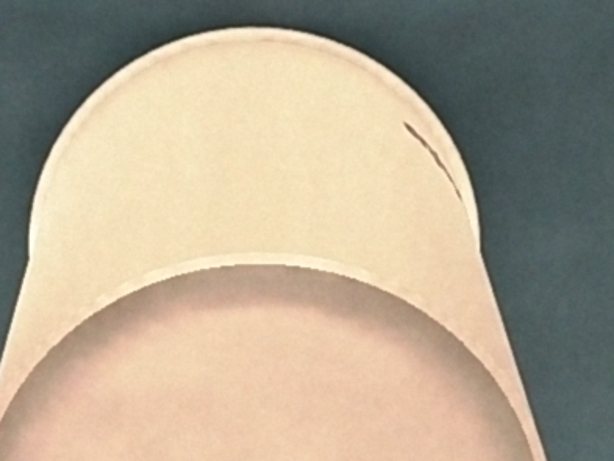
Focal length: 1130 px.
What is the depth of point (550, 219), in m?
0.19
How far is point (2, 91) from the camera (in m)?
0.18
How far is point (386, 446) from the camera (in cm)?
10.6
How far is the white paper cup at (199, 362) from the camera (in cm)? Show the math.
Actual size ≈ 4.6 cm
Endpoints: (0, 362), (515, 362)
Size in the image = 515 − 0 = 515 px
Distance = focal length × actual size / size in the image = 1130 × 4.6 / 515 = 10.1 cm
